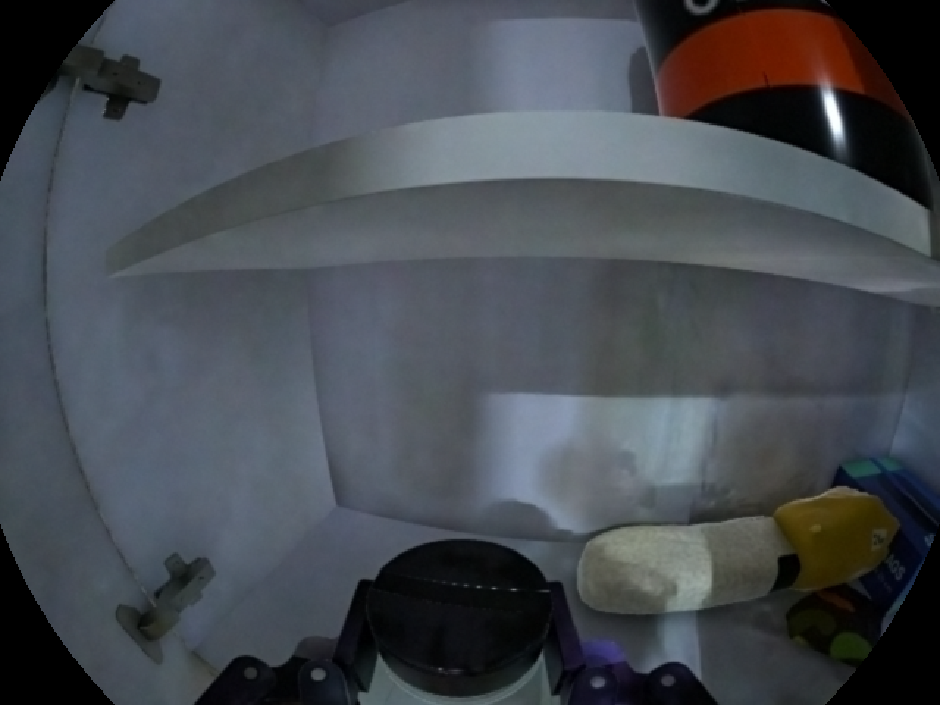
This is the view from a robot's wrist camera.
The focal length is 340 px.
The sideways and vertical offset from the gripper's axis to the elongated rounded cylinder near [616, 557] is 13.0 centimeters to the right and 11.1 centimeters down.
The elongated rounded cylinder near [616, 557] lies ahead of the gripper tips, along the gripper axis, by 12.4 centimeters.
